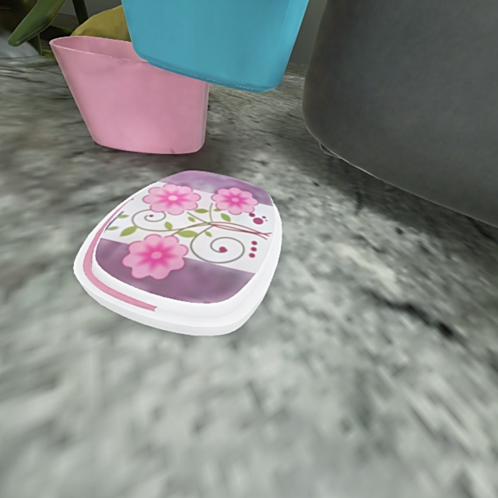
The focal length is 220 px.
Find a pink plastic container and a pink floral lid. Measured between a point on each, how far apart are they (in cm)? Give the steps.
Pink plastic container: at (145, 92), depth ~ 24.2 cm
Pink floral lid: at (190, 267), depth ~ 14.5 cm
Offset across the image ~ 20.1 cm
Depth offset = 24.2 - 14.5 = 9.7 cm
Distance = sqrt(offset across the image**2 + depth offset**2) = sqrt(20.1**2 + 9.7**2) = 22.3 cm
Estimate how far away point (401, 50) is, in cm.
18.6
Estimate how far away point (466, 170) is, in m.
0.19
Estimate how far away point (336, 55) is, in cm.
23.4
